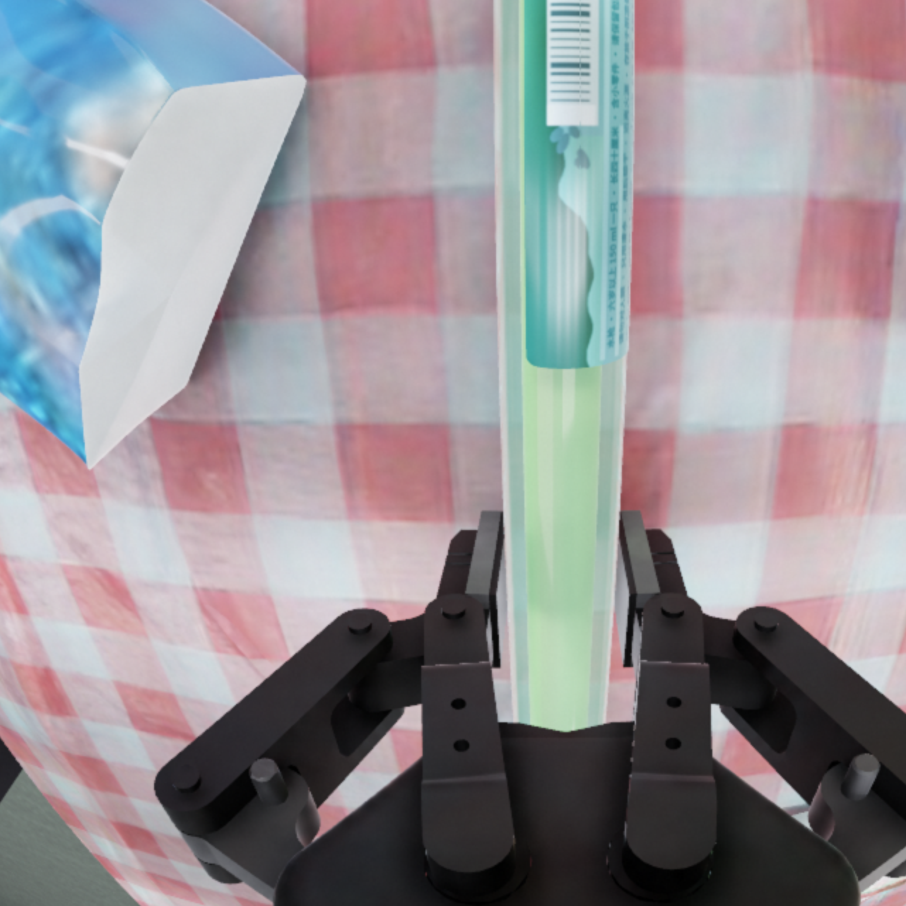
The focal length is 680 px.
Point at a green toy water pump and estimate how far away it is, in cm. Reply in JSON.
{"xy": [568, 537], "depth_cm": 14.5}
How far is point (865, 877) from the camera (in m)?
0.074
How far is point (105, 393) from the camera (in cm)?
12.1
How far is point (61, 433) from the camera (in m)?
0.120
